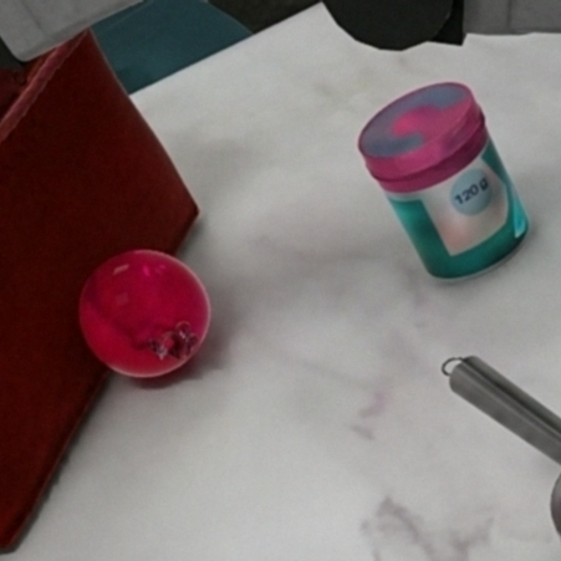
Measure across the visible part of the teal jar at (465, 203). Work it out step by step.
Real size ≈ 6.7 cm
Endpoints: (406, 234), (511, 180)
Size in pixels = sqrt((511 - 406)^2 + (234 - 180)^2) = 118 px
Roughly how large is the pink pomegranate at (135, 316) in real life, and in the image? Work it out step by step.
Real size ≈ 7.8 cm
Endpoints: (87, 341), (201, 284)
Size in pixels = sqrt((201 - 87)^2 + (341 - 284)^2) = 127 px
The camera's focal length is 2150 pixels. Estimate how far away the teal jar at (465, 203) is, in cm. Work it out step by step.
Depth = focal length * real size / size in pixels = 2150 * 6.7 / 118 = 122.1 cm
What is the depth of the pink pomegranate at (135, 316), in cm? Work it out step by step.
Depth = focal length * real size / size in pixels = 2150 * 7.8 / 127 = 132.0 cm
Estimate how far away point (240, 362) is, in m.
1.309
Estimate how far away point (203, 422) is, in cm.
127.8
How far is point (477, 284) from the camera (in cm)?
124.8
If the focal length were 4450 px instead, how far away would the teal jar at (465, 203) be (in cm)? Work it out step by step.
Depth = focal length * real size / size in pixels = 4450 * 6.7 / 118 = 252.7 cm
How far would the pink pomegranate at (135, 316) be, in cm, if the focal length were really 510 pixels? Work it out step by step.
Depth = focal length * real size / size in pixels = 510 * 7.8 / 127 = 31.3 cm
